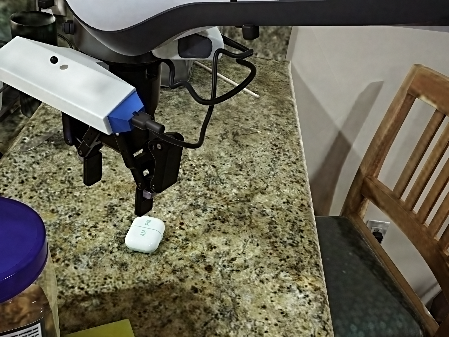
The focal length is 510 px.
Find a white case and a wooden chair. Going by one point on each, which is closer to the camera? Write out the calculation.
White case: pixel (138, 237), depth ≈ 66.1 cm
Wooden chair: pixel (357, 270), depth ≈ 116.6 cm
Compare the depths: 66.1 < 116.6
Closer to the camera: white case
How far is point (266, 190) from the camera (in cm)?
82.2
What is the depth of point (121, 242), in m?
0.681
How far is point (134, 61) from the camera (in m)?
0.430
